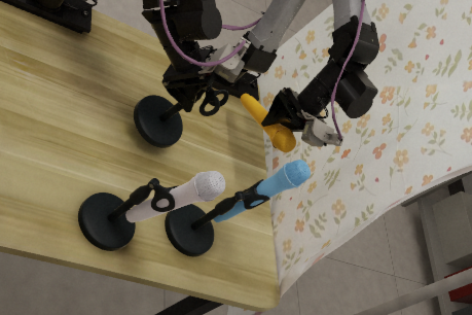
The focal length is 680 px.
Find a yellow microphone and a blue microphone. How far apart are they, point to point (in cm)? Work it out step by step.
Yellow microphone: pixel (283, 143), depth ≈ 138.5 cm
Blue microphone: pixel (287, 176), depth ≈ 123.2 cm
Offset across the image ≈ 7.0 cm
Depth offset = 138.5 − 123.2 = 15.3 cm
Total distance = √(offset across the image² + depth offset²) = √(7.0² + 15.3²) = 16.8 cm
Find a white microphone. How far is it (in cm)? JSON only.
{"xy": [202, 187], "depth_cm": 108.4}
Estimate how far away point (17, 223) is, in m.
1.18
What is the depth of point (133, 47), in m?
1.53
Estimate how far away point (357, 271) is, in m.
2.86
